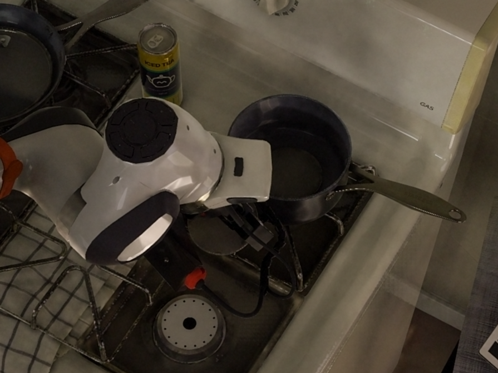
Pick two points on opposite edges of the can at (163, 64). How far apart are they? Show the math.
Actual size ≈ 5.6 cm
Endpoints: (139, 66), (180, 63)
Apparent size = √((180 - 139)² + (66 - 63)²) = 41 px
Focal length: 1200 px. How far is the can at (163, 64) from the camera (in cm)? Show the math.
Depth = focal length · actual size / apparent size = 1200 · 5.6 / 41 = 163.9 cm
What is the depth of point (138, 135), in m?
1.148
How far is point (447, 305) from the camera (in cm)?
252.5
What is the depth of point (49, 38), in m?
1.724
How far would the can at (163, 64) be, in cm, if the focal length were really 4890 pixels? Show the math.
Depth = focal length · actual size / apparent size = 4890 · 5.6 / 41 = 667.9 cm
